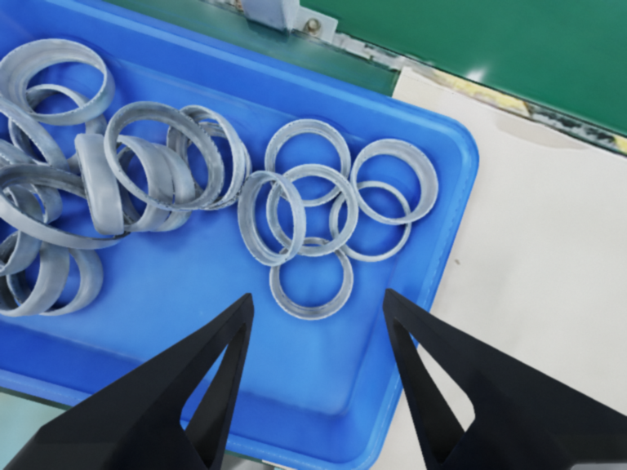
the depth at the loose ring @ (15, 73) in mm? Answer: 137
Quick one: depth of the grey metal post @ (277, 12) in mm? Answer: 132
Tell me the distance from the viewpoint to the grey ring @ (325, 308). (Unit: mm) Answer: 158
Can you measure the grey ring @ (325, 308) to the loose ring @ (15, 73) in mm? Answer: 258
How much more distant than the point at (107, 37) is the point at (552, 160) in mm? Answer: 26
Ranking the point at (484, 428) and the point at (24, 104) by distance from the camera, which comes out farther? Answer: point at (24, 104)
